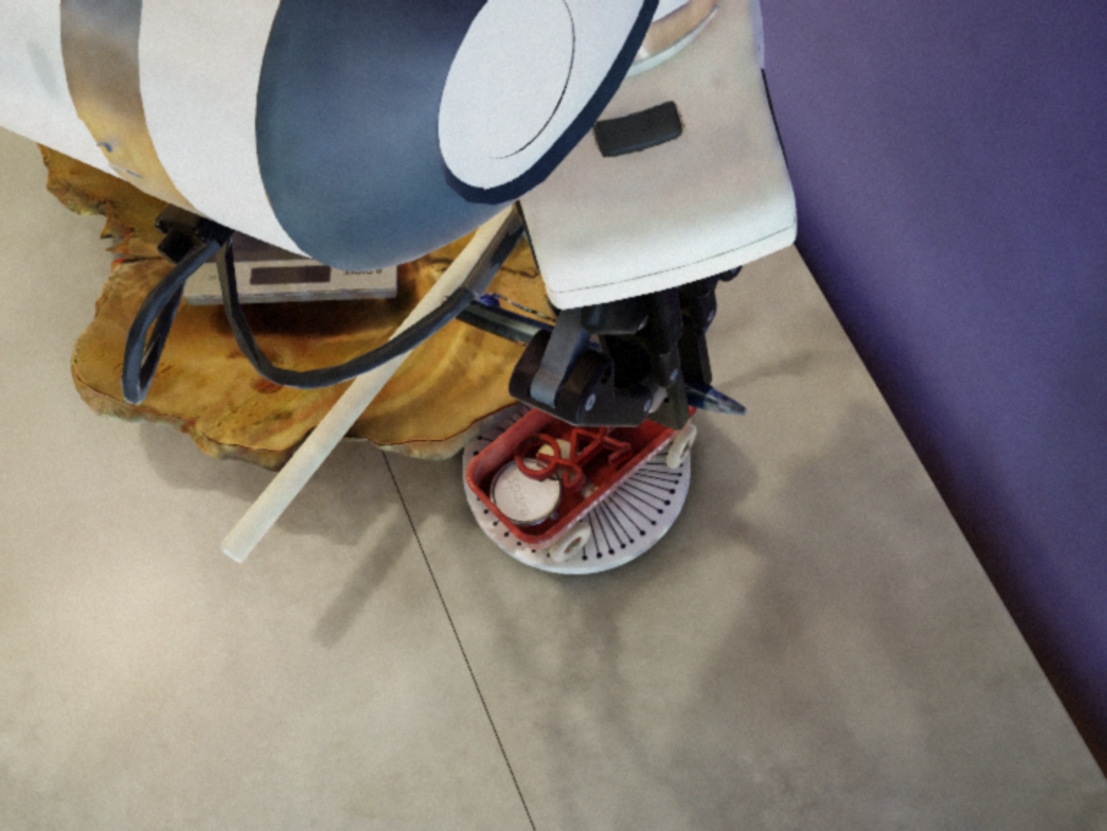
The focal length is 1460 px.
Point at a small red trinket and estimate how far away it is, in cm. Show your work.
Pixel: (552, 460)
Edges: (518, 468), (632, 451)
Size in pixels = sqrt((632 - 518)**2 + (468 - 451)**2) = 115 px
Real size ~ 4.9 cm
Distance = focal length * real size / size in pixels = 1460 * 4.9 / 115 = 62.2 cm
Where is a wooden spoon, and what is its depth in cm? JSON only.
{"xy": [368, 387], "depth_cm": 62.8}
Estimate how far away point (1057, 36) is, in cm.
44.0
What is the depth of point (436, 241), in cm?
28.4
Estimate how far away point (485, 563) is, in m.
0.655
